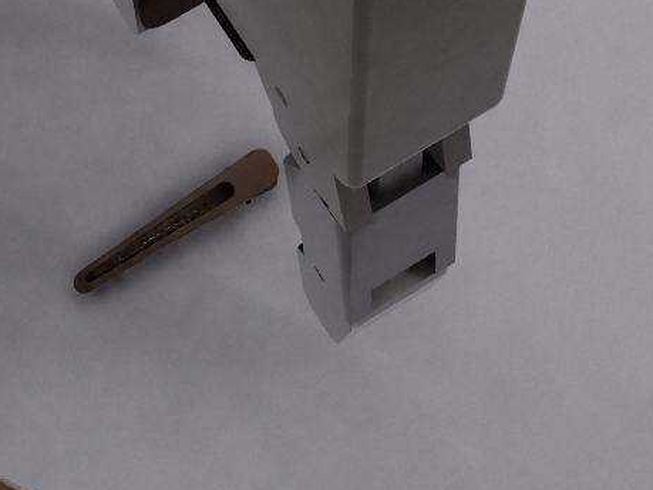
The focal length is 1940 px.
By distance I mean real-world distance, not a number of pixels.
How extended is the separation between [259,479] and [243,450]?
1.1cm

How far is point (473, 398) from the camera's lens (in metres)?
0.664

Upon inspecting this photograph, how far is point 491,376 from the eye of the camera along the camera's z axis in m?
0.666

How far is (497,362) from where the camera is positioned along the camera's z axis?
2.187 ft

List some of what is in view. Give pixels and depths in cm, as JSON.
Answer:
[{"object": "brown hair clip", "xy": [259, 170], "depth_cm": 65.8}]

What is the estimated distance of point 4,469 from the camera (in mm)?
648

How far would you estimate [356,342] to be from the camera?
665 millimetres

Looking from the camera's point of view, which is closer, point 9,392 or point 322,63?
point 322,63

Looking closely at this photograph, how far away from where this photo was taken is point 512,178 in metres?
0.680

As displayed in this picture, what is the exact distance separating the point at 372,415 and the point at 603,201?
0.366 feet

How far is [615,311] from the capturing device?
0.673m

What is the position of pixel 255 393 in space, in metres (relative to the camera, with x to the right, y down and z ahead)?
(-0.024, 0.050, 0.659)

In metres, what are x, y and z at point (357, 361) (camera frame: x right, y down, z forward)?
(0.011, 0.040, 0.663)

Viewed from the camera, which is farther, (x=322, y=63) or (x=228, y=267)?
(x=228, y=267)

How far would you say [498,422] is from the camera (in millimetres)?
663

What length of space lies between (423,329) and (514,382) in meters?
0.036

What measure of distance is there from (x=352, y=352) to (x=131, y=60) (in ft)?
0.418
